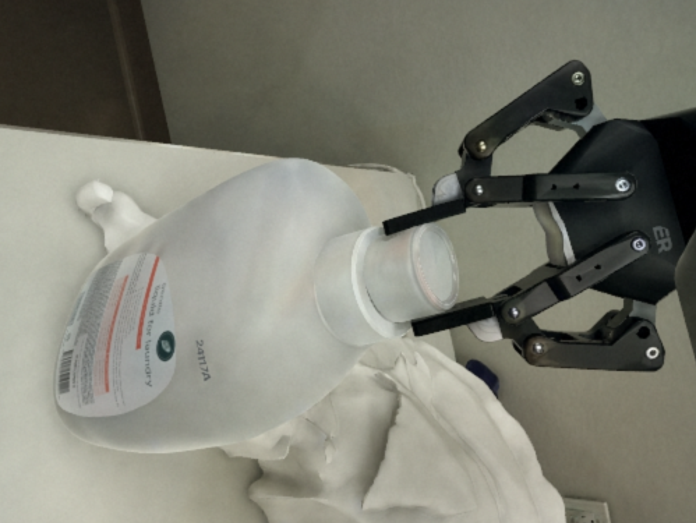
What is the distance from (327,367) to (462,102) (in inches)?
29.91

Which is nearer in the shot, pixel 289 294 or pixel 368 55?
pixel 289 294

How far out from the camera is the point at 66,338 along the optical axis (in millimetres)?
338

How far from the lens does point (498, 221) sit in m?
0.848

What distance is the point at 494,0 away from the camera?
0.819m

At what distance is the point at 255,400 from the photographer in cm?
23.4

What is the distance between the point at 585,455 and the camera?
0.792 metres

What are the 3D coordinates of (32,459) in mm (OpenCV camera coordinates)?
(-239, 150, 353)

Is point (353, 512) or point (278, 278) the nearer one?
point (278, 278)

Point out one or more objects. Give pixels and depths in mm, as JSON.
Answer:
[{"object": "white detergent jug", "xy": [255, 253], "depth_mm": 235}, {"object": "wall socket", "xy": [578, 512], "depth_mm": 794}]

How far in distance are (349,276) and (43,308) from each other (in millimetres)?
304

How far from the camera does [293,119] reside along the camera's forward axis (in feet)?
3.697

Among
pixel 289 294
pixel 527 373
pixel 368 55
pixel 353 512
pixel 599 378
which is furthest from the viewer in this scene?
pixel 368 55

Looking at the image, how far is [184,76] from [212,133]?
20.8 cm

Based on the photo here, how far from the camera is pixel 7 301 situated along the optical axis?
363 mm

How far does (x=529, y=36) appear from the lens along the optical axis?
0.789m

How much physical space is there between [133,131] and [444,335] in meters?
1.202

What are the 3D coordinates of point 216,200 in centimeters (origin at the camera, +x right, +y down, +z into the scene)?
(-7.9, -3.7, 28.2)
